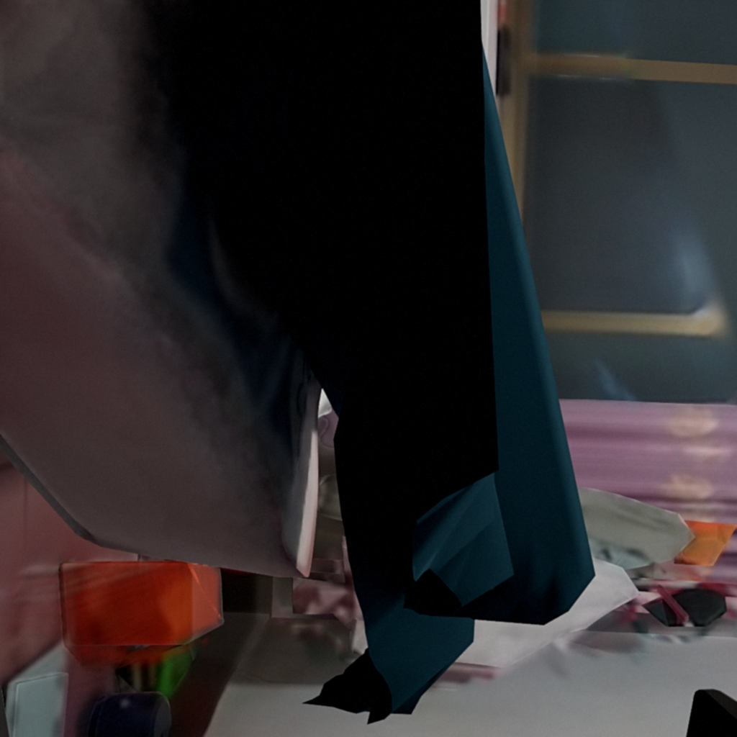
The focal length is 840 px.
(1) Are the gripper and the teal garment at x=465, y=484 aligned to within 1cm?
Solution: No
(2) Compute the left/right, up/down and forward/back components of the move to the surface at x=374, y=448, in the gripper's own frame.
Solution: 0.4cm to the right; 2.0cm down; 12.5cm forward
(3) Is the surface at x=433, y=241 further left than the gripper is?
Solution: No
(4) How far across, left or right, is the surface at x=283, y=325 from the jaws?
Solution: 2.5cm to the left
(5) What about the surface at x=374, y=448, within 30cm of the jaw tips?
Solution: Yes
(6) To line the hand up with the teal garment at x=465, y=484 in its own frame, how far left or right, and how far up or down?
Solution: 2.0cm to the right; 1.1cm up
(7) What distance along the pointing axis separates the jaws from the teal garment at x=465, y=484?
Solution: 4.4cm
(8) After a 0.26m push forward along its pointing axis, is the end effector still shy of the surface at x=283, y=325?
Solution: No
